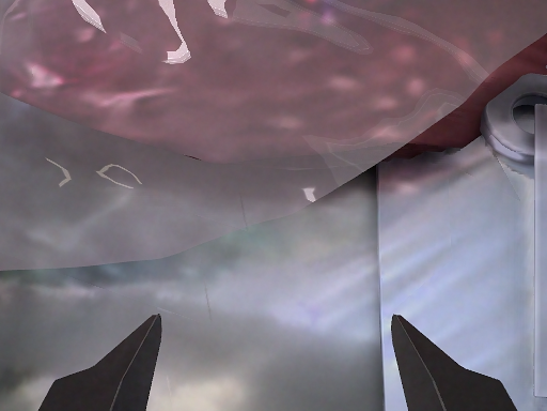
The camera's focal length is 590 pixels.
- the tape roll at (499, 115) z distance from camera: 27.8 cm.
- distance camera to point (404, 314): 27.6 cm.
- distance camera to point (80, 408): 9.7 cm.
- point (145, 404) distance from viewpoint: 12.3 cm.
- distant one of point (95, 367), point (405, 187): Point (405, 187).
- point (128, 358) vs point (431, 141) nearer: Point (128, 358).
